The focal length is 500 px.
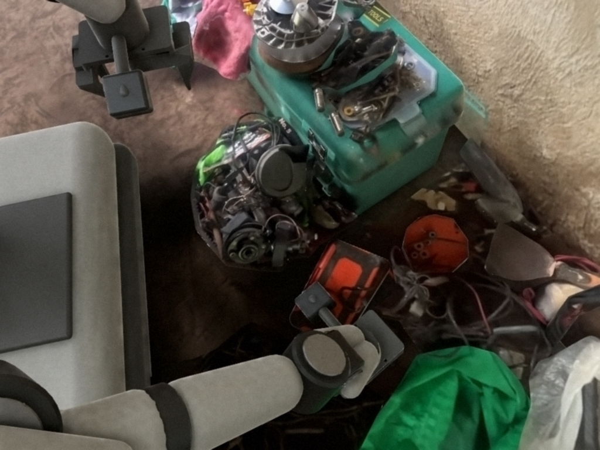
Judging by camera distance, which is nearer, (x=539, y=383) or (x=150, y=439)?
(x=150, y=439)

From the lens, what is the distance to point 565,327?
685mm

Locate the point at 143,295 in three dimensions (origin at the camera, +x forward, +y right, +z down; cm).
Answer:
(73.8, -22.9, 10.4)

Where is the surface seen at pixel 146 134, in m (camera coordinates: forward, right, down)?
(0.951, -0.290, -0.171)

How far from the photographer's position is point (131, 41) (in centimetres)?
53.7

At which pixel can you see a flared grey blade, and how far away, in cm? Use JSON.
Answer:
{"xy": [537, 263], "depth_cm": 73.7}

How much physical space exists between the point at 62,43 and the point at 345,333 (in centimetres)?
89.7

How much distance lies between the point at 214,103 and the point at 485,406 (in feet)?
2.282

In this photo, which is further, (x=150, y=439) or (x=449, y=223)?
(x=449, y=223)

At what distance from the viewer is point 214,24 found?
79.2 centimetres

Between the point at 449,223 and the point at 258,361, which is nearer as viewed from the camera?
the point at 258,361

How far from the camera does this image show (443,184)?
2.809 feet

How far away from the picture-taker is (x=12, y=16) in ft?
3.650

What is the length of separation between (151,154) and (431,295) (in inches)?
22.00

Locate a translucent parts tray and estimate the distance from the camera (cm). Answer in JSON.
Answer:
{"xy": [400, 102], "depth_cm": 68.3}

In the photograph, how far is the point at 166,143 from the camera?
36.95 inches

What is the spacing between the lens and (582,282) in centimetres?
72.2

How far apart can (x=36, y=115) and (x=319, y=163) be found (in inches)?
23.66

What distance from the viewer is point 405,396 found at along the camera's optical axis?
2.161 feet
